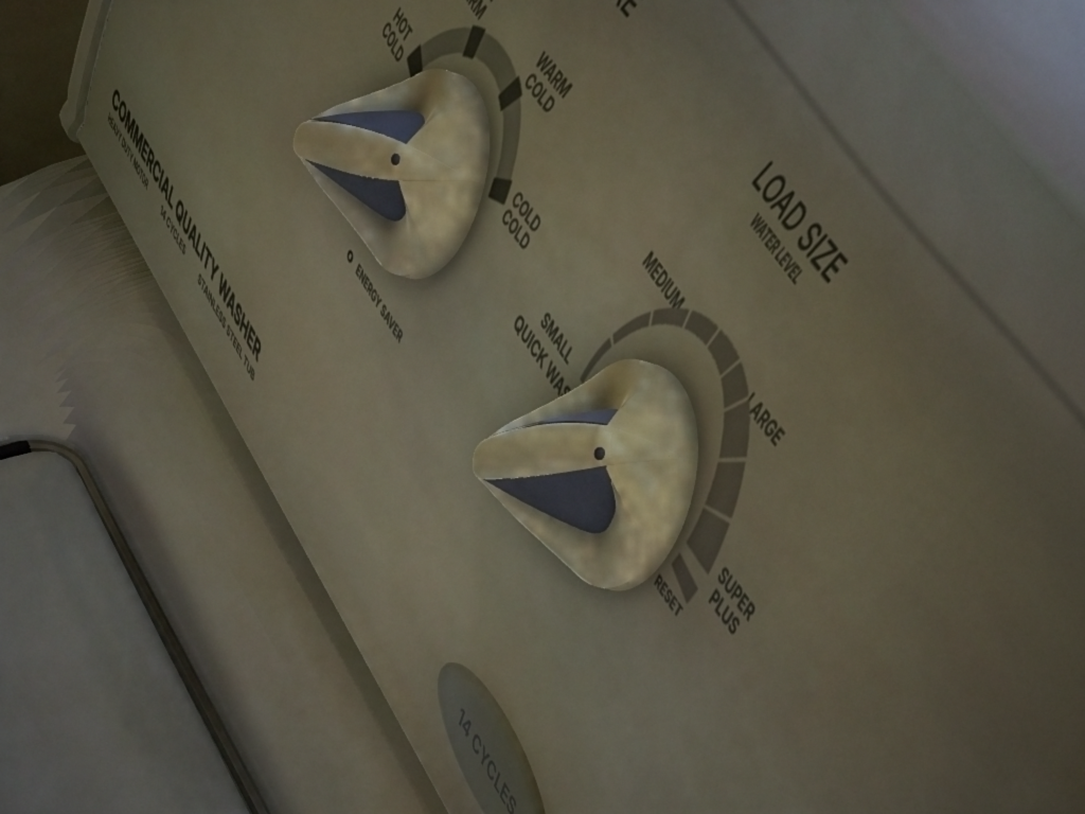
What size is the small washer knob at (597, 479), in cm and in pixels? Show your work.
True span ≈ 3.7 cm
Edges: (536, 537), (687, 394)
Span in pixels = sqrt((687 - 536)^2 + (537 - 394)^2) = 208 px
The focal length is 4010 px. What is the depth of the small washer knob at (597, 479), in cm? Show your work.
Distance from the camera = focal length * true span / span in pixels = 4010 * 3.7 / 208 = 71.3 cm
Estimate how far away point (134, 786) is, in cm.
76.9
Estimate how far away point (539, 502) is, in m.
0.680
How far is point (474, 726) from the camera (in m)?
0.717
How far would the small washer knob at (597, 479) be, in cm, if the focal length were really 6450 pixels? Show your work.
Distance from the camera = focal length * true span / span in pixels = 6450 * 3.7 / 208 = 114.7 cm
